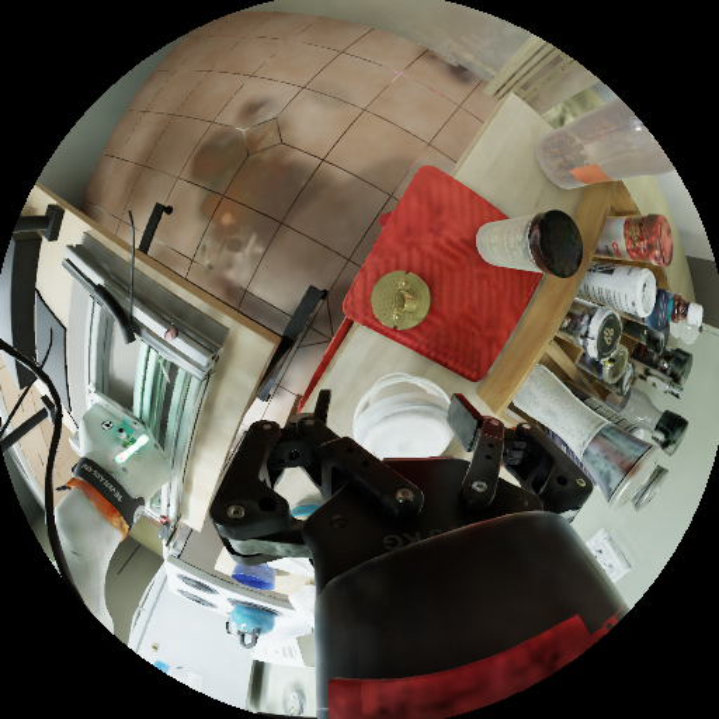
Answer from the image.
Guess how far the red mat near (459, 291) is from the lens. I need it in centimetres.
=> 23.9 cm.
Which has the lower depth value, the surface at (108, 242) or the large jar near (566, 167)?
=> The large jar near (566, 167).
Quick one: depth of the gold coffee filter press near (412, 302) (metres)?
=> 0.209 m.
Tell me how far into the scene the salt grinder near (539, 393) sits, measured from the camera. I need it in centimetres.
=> 23.0 cm.
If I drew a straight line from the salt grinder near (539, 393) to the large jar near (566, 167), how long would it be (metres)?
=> 0.258 m.
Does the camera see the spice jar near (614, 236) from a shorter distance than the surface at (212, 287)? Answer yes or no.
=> Yes.
